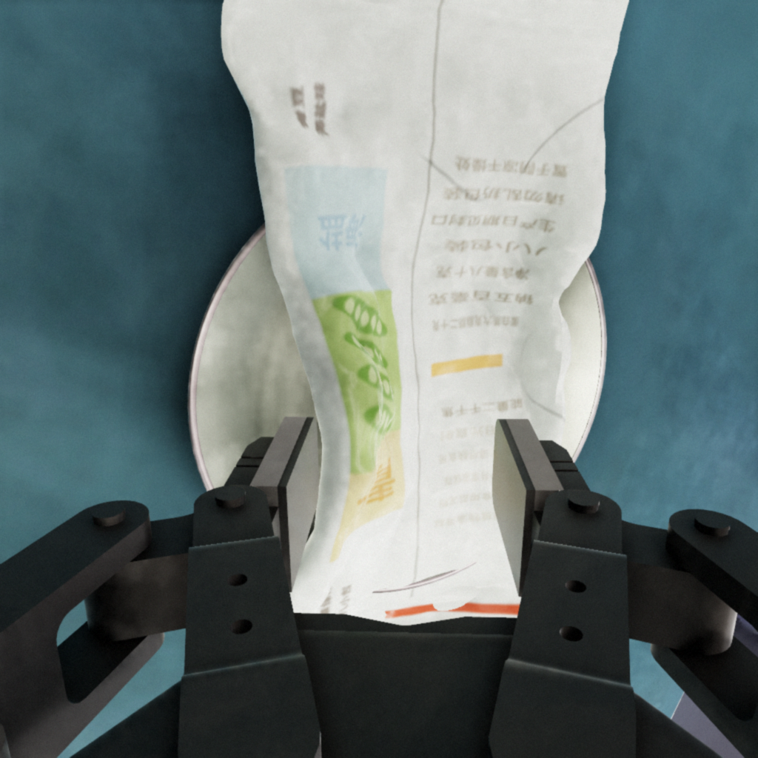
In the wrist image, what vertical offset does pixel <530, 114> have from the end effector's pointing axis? About 77 millimeters up.
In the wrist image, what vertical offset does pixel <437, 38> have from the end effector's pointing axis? About 94 millimeters up.
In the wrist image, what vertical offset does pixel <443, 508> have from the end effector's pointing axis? About 42 millimeters down.
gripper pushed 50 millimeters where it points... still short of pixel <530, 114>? yes
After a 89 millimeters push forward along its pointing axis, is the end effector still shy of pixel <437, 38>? no
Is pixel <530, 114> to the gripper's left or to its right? Hmm, right.
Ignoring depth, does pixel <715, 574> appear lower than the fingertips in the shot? Yes.
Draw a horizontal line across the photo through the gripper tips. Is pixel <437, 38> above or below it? In the photo, pixel <437, 38> is above the gripper tips.
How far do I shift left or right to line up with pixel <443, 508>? 13 millimeters to the right or so.
